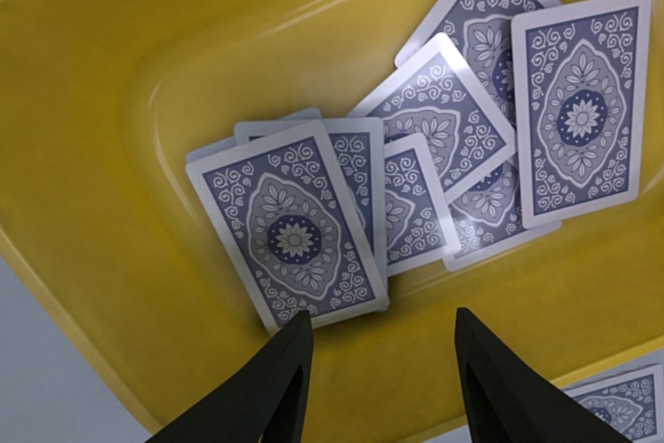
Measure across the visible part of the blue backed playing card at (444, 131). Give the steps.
Real size ≈ 5.7 cm
Endpoints: (392, 73), (484, 176)
Apparent size = √((484 − 392)² + (176 − 73)²) = 138 px
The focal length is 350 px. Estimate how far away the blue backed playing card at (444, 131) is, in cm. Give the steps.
Distance from the camera = focal length × real size ÷ apparent size = 350 × 5.7 ÷ 138 = 14.5 cm
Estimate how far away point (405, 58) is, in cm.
13.4
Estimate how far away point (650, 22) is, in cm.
14.1
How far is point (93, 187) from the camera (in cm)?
11.5
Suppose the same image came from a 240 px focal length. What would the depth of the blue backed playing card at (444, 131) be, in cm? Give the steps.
Distance from the camera = focal length × real size ÷ apparent size = 240 × 5.7 ÷ 138 = 9.9 cm
